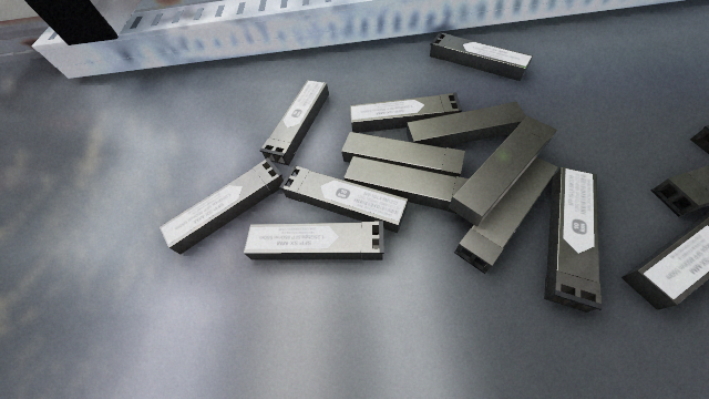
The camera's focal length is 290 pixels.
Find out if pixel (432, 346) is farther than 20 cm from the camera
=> No.
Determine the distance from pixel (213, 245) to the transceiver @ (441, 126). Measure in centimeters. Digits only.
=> 12.2
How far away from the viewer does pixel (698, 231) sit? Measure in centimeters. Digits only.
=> 10.5
